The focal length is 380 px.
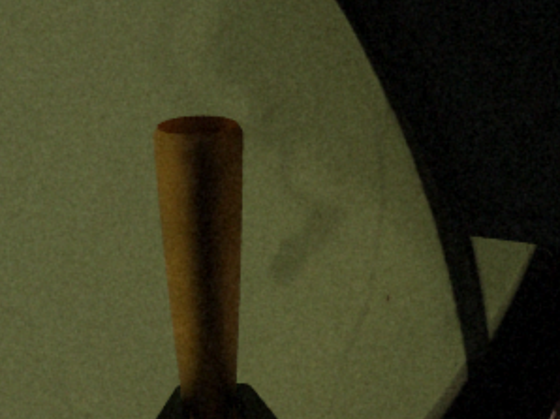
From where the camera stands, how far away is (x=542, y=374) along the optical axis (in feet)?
1.481

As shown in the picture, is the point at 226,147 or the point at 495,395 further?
the point at 495,395

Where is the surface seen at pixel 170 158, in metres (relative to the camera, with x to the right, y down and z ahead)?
(-0.014, -0.007, 0.046)

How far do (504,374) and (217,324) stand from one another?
0.626 m

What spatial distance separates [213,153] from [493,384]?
0.641 meters

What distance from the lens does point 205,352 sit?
6.1 centimetres

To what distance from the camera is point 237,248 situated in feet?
0.184

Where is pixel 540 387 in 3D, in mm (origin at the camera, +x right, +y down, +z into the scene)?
(407, 241, 432)

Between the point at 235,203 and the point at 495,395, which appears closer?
the point at 235,203

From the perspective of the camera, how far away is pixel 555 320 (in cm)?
53.0

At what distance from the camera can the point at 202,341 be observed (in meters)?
0.059

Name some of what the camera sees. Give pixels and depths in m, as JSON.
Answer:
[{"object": "brass torch nozzle", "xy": [209, 292], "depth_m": 0.055}]

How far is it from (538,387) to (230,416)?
0.584 meters

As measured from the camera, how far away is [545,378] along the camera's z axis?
43.8 cm

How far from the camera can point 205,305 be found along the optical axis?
5.6 centimetres

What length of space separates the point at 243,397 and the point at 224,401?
0.011m

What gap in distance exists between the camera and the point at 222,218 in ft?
0.166
